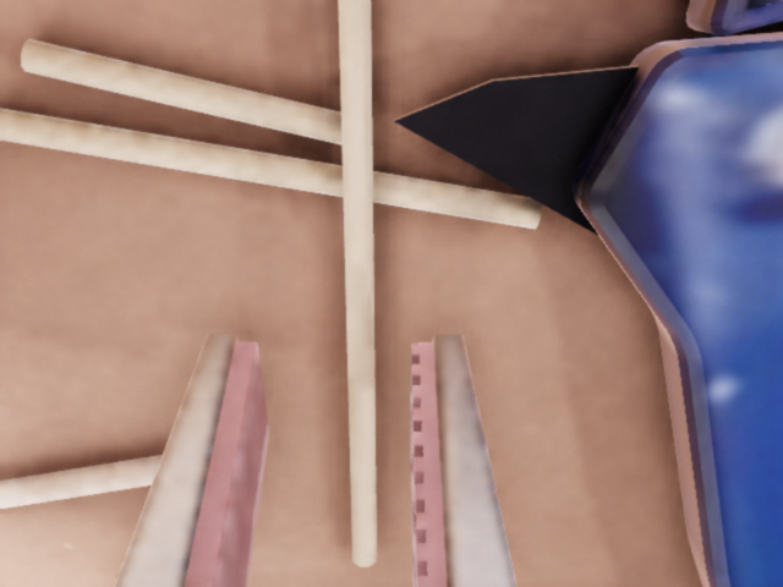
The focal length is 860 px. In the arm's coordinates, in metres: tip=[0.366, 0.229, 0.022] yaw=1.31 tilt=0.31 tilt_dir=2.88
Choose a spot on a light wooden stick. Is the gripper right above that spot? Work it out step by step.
Light wooden stick: at (22, 493)
Going straight down, the gripper lands at: (343, 345)
Error right in the image ≈ -0.055 m
Error up in the image ≈ -0.026 m
Image right, in the arm's axes = (cos(yaw), sin(yaw)) = (cos(1.31), sin(1.31)) = (0.258, 0.966)
Image up, in the arm's axes = (-sin(yaw), cos(yaw)) = (-0.966, 0.258)
Move = error right × image right + error up × image up = -0.055 × (0.258, 0.966) + (-0.026) × (-0.966, 0.258) = (0.011, -0.060) m
Goal = tip + move = (0.366, 0.229) + (0.011, -0.060) = (0.377, 0.169) m
Distance to move = √(0.011² + (-0.060)²) = 0.061 m
Lined up (within 0.02 m)? 0.061 ≥ 0.02, so no
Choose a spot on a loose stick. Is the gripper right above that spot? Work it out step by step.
Loose stick: at (352, 14)
Going straight down, the gripper lands at: (343, 345)
Error right in the image ≈ 0.003 m
Error up in the image ≈ 0.052 m
Image right, in the arm's axes = (cos(yaw), sin(yaw)) = (cos(1.31), sin(1.31)) = (0.258, 0.966)
Image up, in the arm's axes = (-sin(yaw), cos(yaw)) = (-0.966, 0.258)
Move = error right × image right + error up × image up = 0.003 × (0.258, 0.966) + 0.052 × (-0.966, 0.258) = (-0.049, 0.016) m
Goal = tip + move = (0.366, 0.229) + (-0.049, 0.016) = (0.317, 0.245) m
Distance to move = √((-0.049)² + 0.016²) = 0.052 m
Lined up (within 0.02 m)? 0.052 ≥ 0.02, so no
